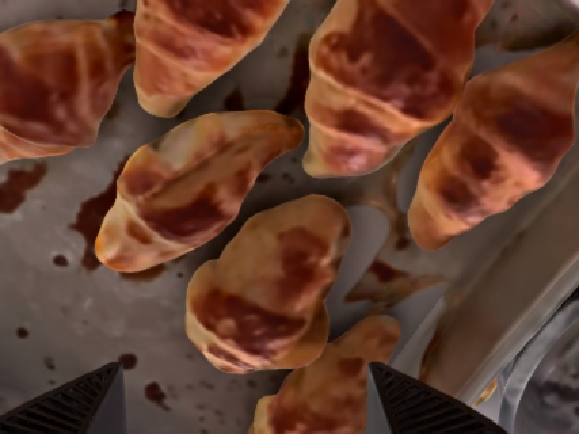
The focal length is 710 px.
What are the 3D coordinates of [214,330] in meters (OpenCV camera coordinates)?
(-0.030, 0.045, 0.282)

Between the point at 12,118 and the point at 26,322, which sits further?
the point at 26,322

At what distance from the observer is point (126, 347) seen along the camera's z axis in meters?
0.330

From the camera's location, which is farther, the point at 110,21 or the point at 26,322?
the point at 26,322

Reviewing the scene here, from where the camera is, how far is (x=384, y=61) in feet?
0.773

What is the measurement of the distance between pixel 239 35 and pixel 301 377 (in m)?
0.154

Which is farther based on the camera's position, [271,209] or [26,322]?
[26,322]

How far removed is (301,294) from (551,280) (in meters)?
0.096

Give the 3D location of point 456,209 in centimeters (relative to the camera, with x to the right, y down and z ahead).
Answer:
(6.4, -0.3, 27.3)

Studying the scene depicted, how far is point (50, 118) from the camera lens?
24.8 centimetres

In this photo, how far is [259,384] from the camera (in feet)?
1.126

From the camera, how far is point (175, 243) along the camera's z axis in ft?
0.873

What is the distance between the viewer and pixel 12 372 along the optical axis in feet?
1.096

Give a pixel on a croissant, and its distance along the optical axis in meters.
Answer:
[503, 155], 0.255 meters

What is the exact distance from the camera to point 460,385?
0.296 metres

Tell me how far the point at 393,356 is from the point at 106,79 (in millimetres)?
184

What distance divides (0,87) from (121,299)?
11.4 centimetres

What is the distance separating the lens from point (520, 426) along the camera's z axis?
1.516 feet
